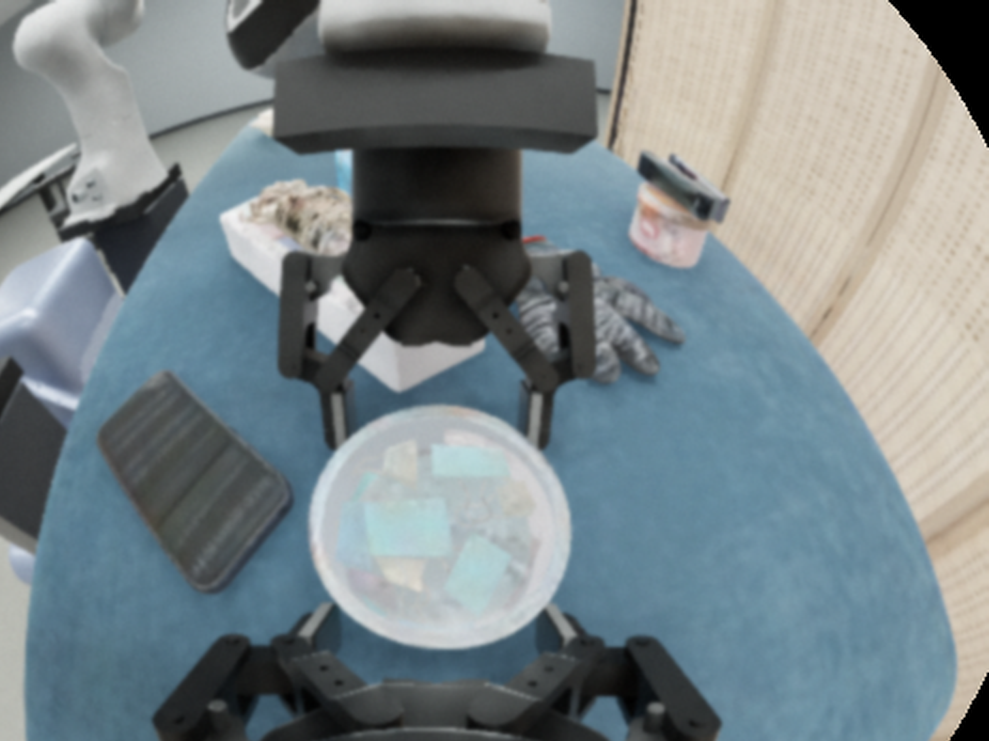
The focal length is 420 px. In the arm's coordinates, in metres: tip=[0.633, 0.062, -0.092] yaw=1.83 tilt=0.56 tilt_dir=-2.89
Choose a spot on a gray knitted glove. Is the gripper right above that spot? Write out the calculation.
Gray knitted glove: pixel (611, 302)
Spot straight below the gripper: (438, 622)
Gap right in the picture ≈ 0.138 m
Gap up in the picture ≈ 0.225 m
Picture right, in the arm's axes = (cos(yaw), sin(yaw)) = (cos(1.83), sin(1.83)) = (-0.256, 0.967)
Picture up, in the arm's axes = (-sin(yaw), cos(yaw)) = (-0.967, -0.256)
Move = gap right * picture right + gap up * picture up = 0.138 * (-0.256, 0.967) + 0.225 * (-0.967, -0.256) = (-0.253, 0.076) m
New position = tip + move = (0.633, 0.062) + (-0.253, 0.076) = (0.380, 0.138) m
Distance to move = sqrt((-0.253)^2 + 0.076^2) = 0.264 m
Lined up (within 0.02 m)? 0.264 >= 0.02, so no
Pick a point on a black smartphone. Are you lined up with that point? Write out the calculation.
Black smartphone: pixel (199, 524)
Spot straight below the gripper: (438, 622)
Gap right in the picture ≈ -0.134 m
Gap up in the picture ≈ 0.044 m
Picture right, in the arm's axes = (cos(yaw), sin(yaw)) = (cos(1.83), sin(1.83)) = (-0.256, 0.967)
Picture up, in the arm's axes = (-sin(yaw), cos(yaw)) = (-0.967, -0.256)
Move = gap right * picture right + gap up * picture up = -0.134 * (-0.256, 0.967) + 0.044 * (-0.967, -0.256) = (-0.008, -0.141) m
New position = tip + move = (0.633, 0.062) + (-0.008, -0.141) = (0.625, -0.079) m
Distance to move = sqrt((-0.008)^2 + (-0.141)^2) = 0.141 m
Lined up (within 0.02 m)? 0.141 >= 0.02, so no
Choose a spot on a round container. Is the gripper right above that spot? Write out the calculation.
Round container: pixel (686, 246)
Spot straight below the gripper: (438, 622)
Gap right in the picture ≈ 0.251 m
Gap up in the picture ≈ 0.314 m
Picture right, in the arm's axes = (cos(yaw), sin(yaw)) = (cos(1.83), sin(1.83)) = (-0.256, 0.967)
Picture up, in the arm's axes = (-sin(yaw), cos(yaw)) = (-0.967, -0.256)
Move = gap right * picture right + gap up * picture up = 0.251 * (-0.256, 0.967) + 0.314 * (-0.967, -0.256) = (-0.368, 0.162) m
New position = tip + move = (0.633, 0.062) + (-0.368, 0.162) = (0.265, 0.224) m
Distance to move = sqrt((-0.368)^2 + 0.162^2) = 0.402 m
Lined up (within 0.02 m)? 0.402 >= 0.02, so no
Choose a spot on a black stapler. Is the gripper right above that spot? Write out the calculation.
Black stapler: pixel (691, 191)
Spot straight below the gripper: (438, 622)
Gap right in the picture ≈ 0.244 m
Gap up in the picture ≈ 0.331 m
Picture right, in the arm's axes = (cos(yaw), sin(yaw)) = (cos(1.83), sin(1.83)) = (-0.256, 0.967)
Picture up, in the arm's axes = (-sin(yaw), cos(yaw)) = (-0.967, -0.256)
Move = gap right * picture right + gap up * picture up = 0.244 * (-0.256, 0.967) + 0.331 * (-0.967, -0.256) = (-0.383, 0.151) m
New position = tip + move = (0.633, 0.062) + (-0.383, 0.151) = (0.250, 0.213) m
Distance to move = sqrt((-0.383)^2 + 0.151^2) = 0.412 m
Lined up (within 0.02 m)? 0.412 >= 0.02, so no
